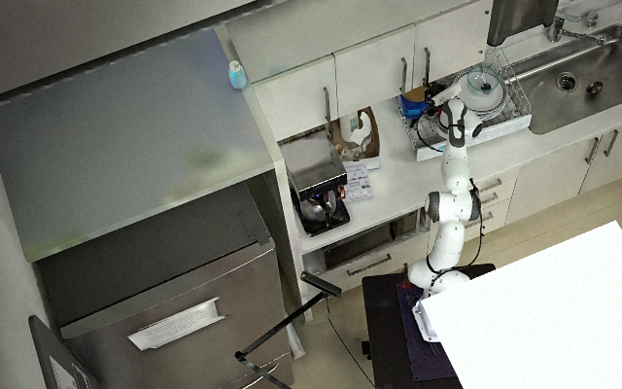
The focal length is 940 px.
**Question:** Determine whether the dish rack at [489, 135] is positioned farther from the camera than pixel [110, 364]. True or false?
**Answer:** True

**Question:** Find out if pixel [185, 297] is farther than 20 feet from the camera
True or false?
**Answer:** False

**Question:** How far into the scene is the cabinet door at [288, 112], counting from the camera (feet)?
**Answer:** Approx. 12.6 feet

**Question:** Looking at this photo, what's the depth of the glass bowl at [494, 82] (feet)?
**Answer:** Approx. 14.8 feet

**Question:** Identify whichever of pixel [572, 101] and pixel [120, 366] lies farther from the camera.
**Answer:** Pixel [572, 101]

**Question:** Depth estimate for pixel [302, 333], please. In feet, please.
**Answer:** Approx. 16.5 feet

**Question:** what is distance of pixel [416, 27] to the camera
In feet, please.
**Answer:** Approx. 12.1 feet

